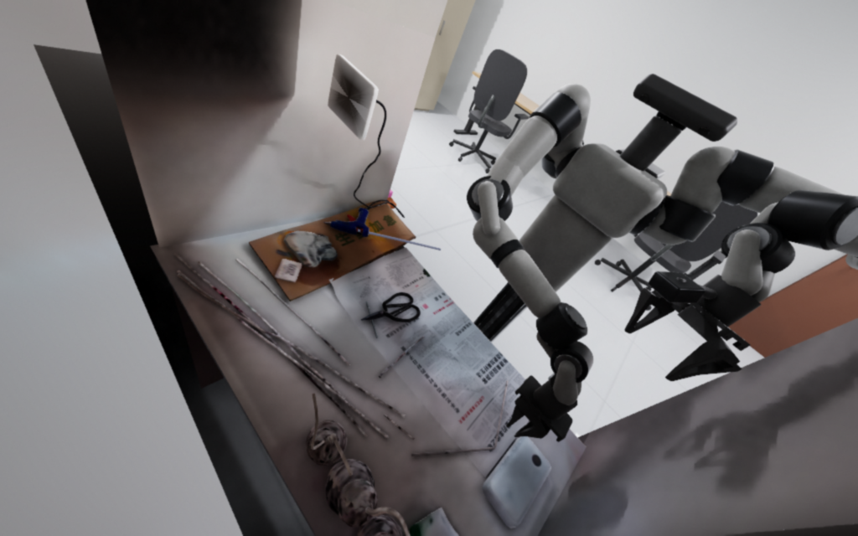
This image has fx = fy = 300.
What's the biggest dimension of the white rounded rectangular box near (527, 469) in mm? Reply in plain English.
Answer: Roughly 147 mm at its longest.
